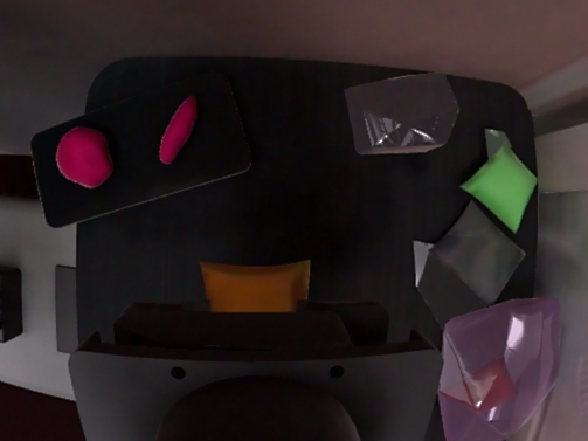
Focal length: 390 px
**need to line up on the clear plastic bag at pixel [427, 118], how much each way**
right by 0.118 m, up by 0.105 m

**sideways and vertical correction to aim the gripper at the translucent purple plastic bag at pixel [498, 376]?**
right by 0.179 m, down by 0.075 m

**My camera shows the light green packet at pixel [500, 184]; should I move up or down in this frame to point straight at it?**
up

**How far ahead of your fingertips is the light green packet at pixel [500, 184], counting only the way the gripper faces?**
0.057 m

